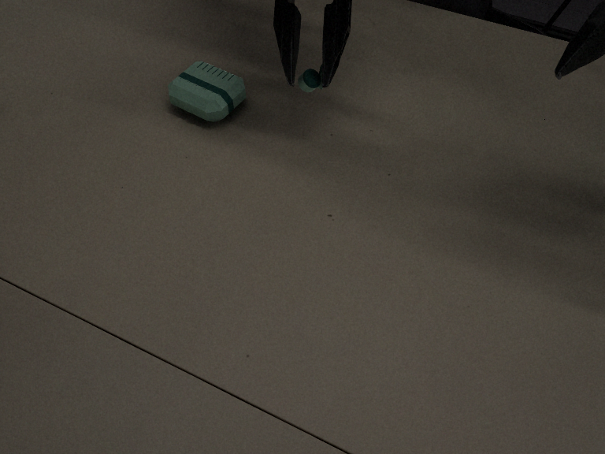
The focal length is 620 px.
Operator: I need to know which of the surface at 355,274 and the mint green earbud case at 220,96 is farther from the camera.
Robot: the mint green earbud case at 220,96
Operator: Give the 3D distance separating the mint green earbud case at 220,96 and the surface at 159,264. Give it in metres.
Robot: 0.142 m
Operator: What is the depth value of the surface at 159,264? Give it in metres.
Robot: 0.396 m
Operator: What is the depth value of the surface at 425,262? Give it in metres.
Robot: 0.392 m
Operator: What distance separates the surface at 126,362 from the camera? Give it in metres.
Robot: 0.354 m
